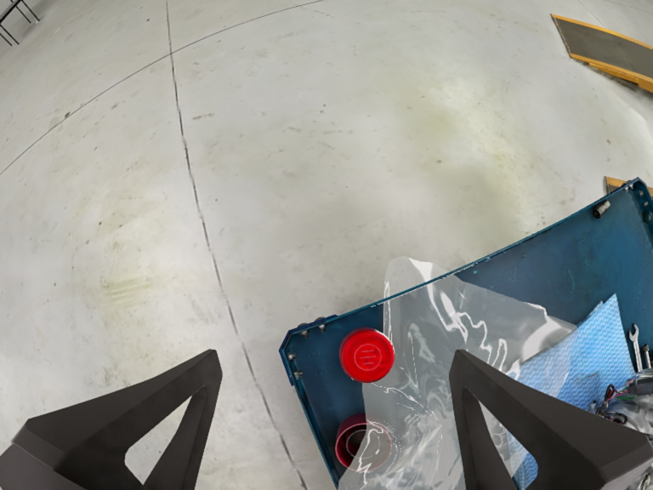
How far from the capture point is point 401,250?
1.13 meters

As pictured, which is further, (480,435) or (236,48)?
(236,48)

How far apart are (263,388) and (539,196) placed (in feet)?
4.58

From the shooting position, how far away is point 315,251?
1.15 meters

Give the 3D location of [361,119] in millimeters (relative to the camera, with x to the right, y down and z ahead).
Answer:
(153, -543, 1275)

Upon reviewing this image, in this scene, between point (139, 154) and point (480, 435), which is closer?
point (480, 435)

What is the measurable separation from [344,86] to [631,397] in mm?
1468

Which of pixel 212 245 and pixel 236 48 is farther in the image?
pixel 236 48

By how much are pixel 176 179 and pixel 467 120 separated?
1339 millimetres

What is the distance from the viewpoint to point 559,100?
1.29m

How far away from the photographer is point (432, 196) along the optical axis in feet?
3.87

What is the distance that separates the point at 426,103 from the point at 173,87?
1295mm

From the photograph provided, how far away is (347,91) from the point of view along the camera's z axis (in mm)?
1316

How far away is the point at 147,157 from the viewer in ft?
4.23

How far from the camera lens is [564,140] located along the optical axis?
122.6cm

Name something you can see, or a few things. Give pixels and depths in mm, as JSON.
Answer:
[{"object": "silver combination wrench", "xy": [638, 360], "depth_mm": 283}]

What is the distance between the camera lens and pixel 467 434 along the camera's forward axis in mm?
82

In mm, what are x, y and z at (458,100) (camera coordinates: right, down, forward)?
(629, -686, 1288)
